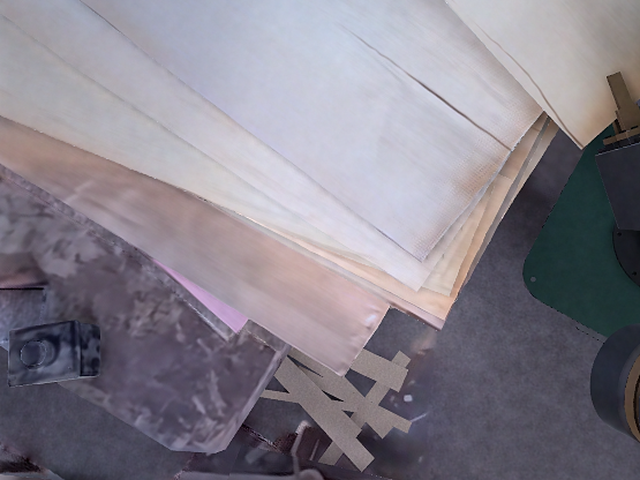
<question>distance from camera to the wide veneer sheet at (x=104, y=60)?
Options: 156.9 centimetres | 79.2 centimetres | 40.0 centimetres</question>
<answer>79.2 centimetres</answer>
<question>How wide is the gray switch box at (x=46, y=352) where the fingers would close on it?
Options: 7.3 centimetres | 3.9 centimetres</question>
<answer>7.3 centimetres</answer>
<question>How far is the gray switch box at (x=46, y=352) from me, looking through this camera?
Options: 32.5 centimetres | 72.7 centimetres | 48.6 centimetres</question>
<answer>72.7 centimetres</answer>
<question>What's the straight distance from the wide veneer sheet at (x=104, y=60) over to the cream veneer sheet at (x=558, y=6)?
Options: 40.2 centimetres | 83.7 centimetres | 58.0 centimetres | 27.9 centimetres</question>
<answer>58.0 centimetres</answer>
